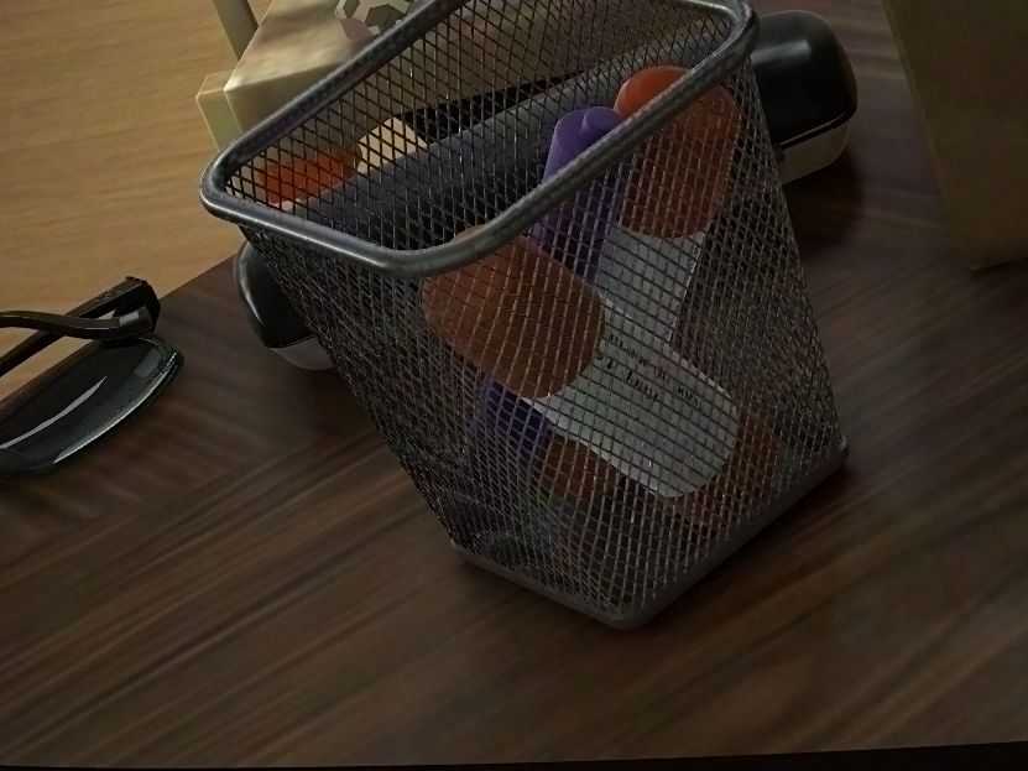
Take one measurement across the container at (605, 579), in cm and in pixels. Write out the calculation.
Physical size ~ 13.5 cm
Edges: (410, 13), (777, 517)
Size in pixels = sqrt((777 - 410)**2 + (517 - 13)**2) = 623 px
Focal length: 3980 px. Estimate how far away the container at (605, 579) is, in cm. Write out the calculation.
Depth = focal length * physical size / size in pixels = 3980 * 13.5 / 623 = 86.2 cm
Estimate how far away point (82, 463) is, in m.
0.978
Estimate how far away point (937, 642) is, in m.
0.799
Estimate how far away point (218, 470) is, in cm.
95.2
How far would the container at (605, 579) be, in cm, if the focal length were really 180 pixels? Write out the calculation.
Depth = focal length * physical size / size in pixels = 180 * 13.5 / 623 = 3.9 cm
